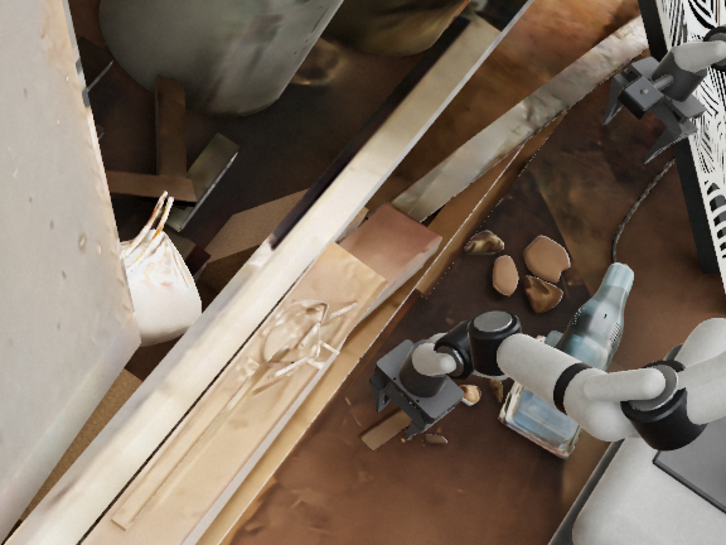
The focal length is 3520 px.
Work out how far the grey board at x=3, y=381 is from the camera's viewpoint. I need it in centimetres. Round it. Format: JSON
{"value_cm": 384}
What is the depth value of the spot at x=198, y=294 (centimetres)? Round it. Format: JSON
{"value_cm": 429}
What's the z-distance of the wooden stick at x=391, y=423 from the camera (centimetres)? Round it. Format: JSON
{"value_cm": 443}
